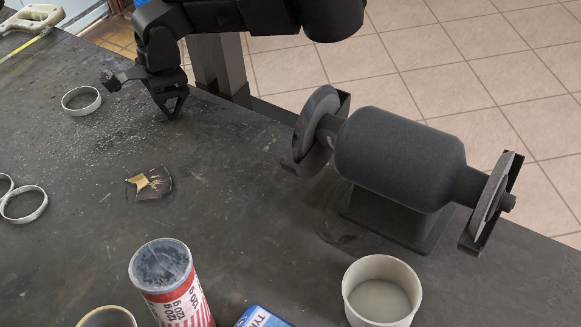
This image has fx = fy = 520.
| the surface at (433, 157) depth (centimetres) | 64 |
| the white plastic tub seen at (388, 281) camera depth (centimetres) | 74 |
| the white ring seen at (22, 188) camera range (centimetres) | 90 |
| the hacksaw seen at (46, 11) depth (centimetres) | 126 |
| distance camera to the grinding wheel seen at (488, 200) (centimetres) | 60 |
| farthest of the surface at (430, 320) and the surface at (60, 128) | surface at (60, 128) |
